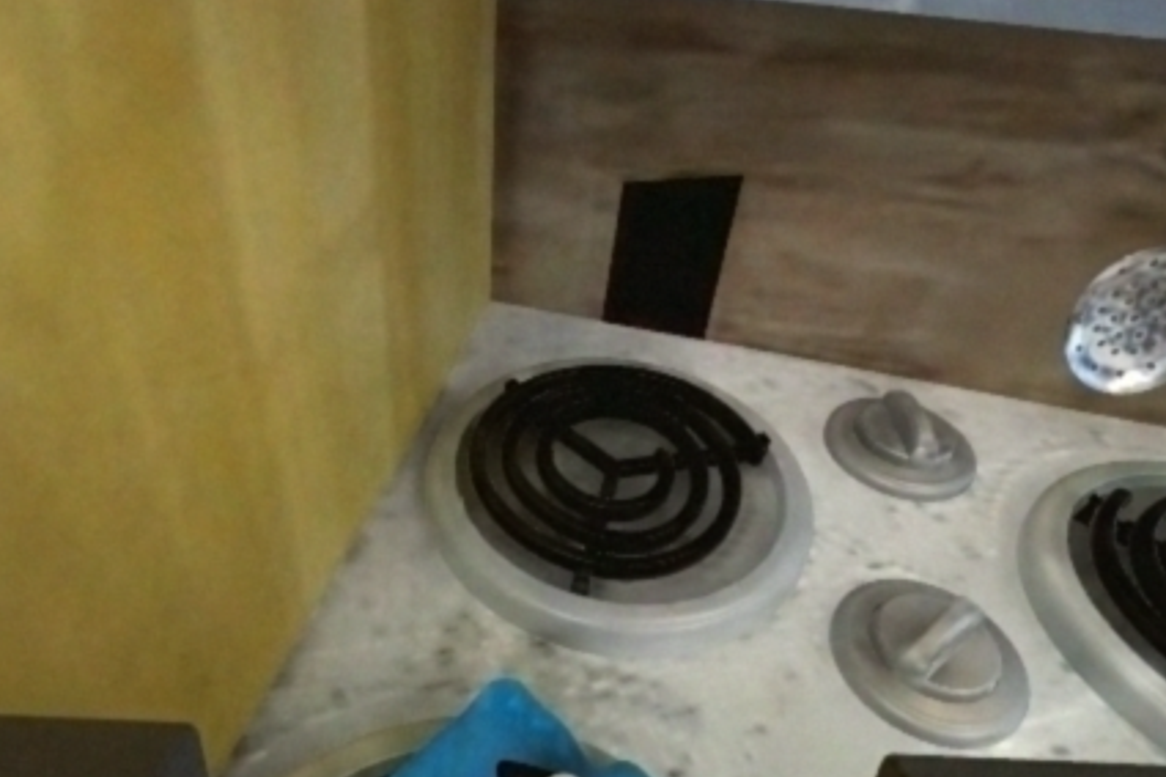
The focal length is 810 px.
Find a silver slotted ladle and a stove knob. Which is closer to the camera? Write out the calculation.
Silver slotted ladle: at (1142, 374), depth ≈ 27.2 cm
Stove knob: at (920, 627), depth ≈ 23.7 cm
Comparison: 23.7 < 27.2
Closer to the camera: stove knob
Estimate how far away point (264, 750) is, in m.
0.21
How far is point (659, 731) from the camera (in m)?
0.22
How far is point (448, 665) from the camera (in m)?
0.24
